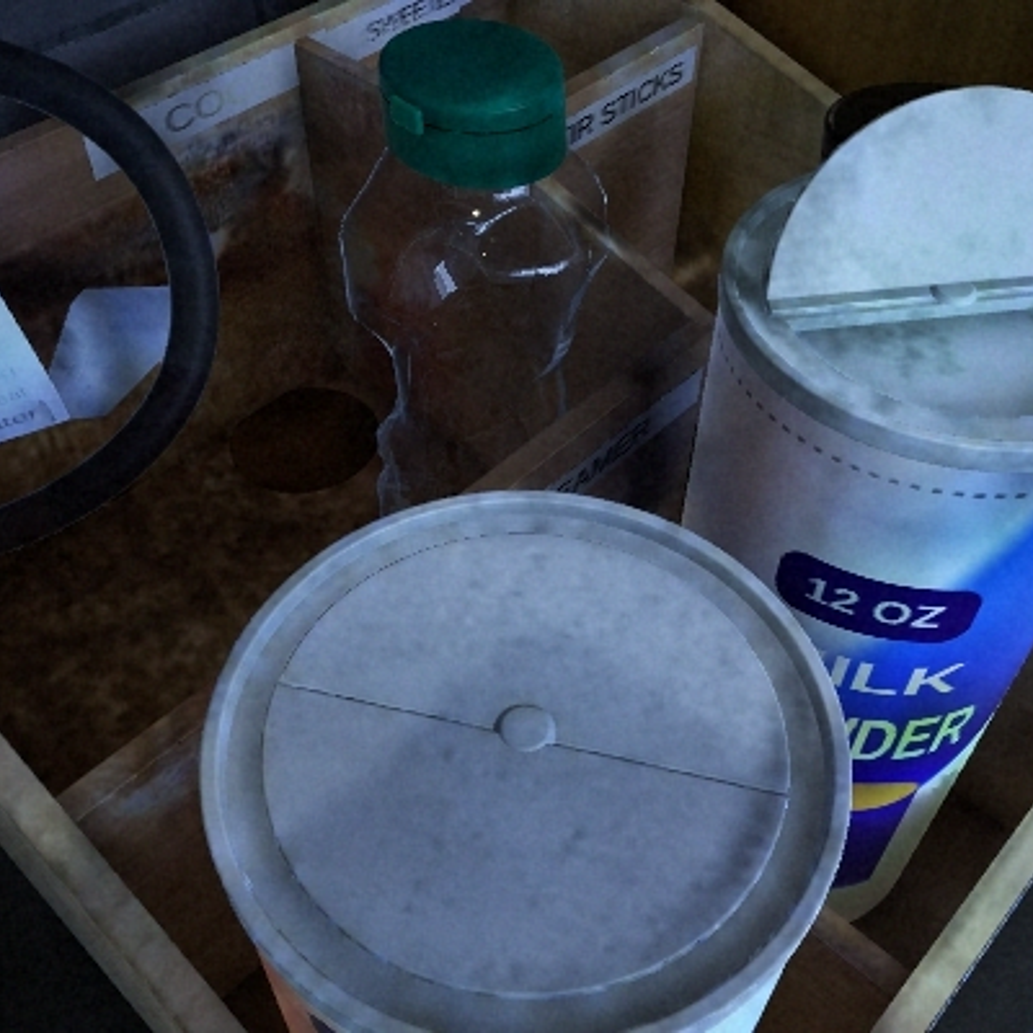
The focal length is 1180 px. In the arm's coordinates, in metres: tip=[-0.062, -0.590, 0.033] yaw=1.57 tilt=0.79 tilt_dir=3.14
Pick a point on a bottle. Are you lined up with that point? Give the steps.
Bottle: pixel (491, 311)
Going straight down, the gripper lands at: (533, 1014)
Offset right in the picture ≈ -0.005 m
Offset up in the picture ≈ 0.165 m
Picture right, in the arm's axes = (cos(yaw), sin(yaw)) = (cos(1.57), sin(1.57)) = (0.001, 1.000)
Picture up, in the arm's axes = (-sin(yaw), cos(yaw)) = (-1.000, 0.001)
Move = offset right · picture right + offset up · picture up = -0.005 · (0.001, 1.000) + 0.165 · (-1.000, 0.001) = (-0.165, -0.005) m
New position = tip + move = (-0.062, -0.590) + (-0.165, -0.005) = (-0.227, -0.595) m
Length of the move = √((-0.165)² + (-0.005)²) = 0.165 m
Lined up (within 0.02 m)? 0.165 ≥ 0.02, so no
